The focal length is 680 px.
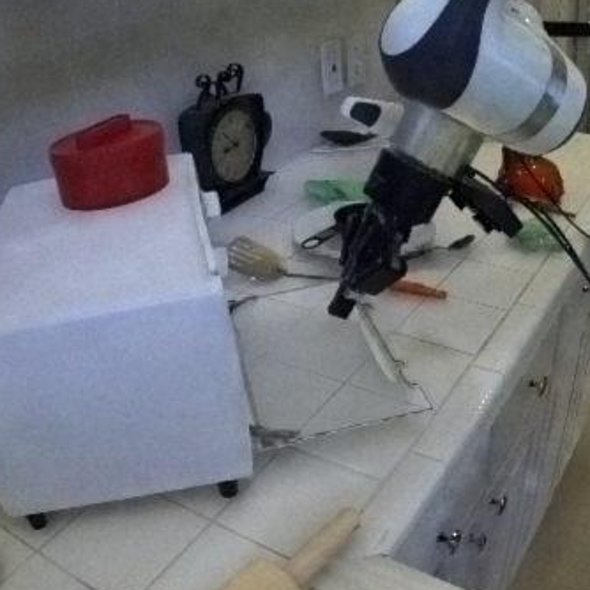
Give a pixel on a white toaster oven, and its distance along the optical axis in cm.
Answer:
(78, 315), 46.4 cm

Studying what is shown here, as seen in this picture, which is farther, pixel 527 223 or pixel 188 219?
pixel 527 223

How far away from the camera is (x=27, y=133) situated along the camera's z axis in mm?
859

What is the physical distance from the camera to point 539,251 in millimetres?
951

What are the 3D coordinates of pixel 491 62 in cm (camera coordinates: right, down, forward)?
(14.0, -17.1, 46.1)

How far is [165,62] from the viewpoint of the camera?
104.0 centimetres

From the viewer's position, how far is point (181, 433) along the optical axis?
1.714 feet

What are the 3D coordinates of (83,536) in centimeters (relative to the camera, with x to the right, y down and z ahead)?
(-18.3, 20.3, 53.8)

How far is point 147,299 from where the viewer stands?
471mm

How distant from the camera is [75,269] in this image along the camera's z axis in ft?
1.74

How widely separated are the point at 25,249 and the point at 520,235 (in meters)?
0.68

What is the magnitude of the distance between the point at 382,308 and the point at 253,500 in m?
0.35

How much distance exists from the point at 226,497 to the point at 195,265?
0.671 ft

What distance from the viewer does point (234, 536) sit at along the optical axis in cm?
53.0

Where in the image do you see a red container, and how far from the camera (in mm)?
(90,175), 625 mm

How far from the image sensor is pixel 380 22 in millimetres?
1567

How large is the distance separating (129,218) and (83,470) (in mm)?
232
